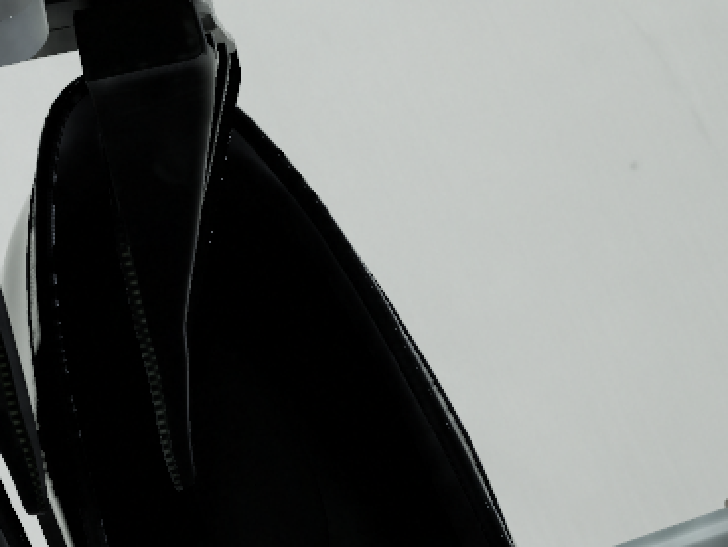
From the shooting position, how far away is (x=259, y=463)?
3.805 ft

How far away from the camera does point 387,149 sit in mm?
1579

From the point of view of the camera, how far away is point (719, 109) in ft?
5.203

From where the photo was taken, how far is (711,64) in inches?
62.61

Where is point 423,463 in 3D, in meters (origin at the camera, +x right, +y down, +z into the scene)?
(0.011, 0.036, 1.163)

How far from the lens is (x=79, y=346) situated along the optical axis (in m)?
1.170

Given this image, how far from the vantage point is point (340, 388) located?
1.168m

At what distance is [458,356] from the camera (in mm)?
1561

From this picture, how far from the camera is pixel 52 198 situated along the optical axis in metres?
1.106

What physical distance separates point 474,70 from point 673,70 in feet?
0.172

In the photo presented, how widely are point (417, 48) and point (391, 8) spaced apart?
13 mm

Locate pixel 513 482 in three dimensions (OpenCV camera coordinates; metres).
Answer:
(0.038, 0.054, 1.550)

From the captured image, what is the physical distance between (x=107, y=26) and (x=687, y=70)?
603 mm

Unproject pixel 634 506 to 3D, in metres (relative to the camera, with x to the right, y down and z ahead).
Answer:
(0.069, 0.060, 1.548)

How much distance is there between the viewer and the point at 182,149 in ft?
3.390
